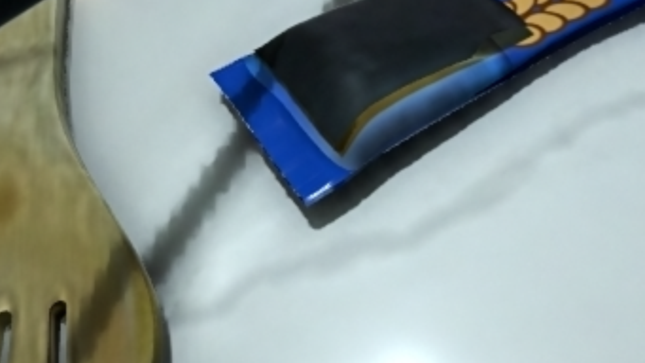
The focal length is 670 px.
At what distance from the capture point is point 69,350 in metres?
0.127

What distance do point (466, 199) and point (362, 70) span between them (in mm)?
35

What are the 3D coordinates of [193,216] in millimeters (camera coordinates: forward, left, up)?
(147, 27, -8)

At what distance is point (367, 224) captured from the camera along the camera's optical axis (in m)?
0.137

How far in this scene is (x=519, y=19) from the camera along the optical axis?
0.512ft

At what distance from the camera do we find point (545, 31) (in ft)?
0.501

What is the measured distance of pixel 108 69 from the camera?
7.26 inches

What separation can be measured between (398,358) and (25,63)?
124 millimetres

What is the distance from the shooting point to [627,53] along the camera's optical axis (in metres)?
0.153

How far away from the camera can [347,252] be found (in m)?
0.134

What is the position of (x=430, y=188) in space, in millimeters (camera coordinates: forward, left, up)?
(140, -23, -1)

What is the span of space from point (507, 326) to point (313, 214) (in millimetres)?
46

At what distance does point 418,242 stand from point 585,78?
0.058 meters

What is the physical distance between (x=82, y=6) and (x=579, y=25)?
0.461 feet

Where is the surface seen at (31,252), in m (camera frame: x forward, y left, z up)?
(0.142, 0.059, -0.014)

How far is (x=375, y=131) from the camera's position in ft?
0.454

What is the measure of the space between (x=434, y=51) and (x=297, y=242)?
0.168 ft

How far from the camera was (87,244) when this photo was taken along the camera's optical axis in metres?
0.139
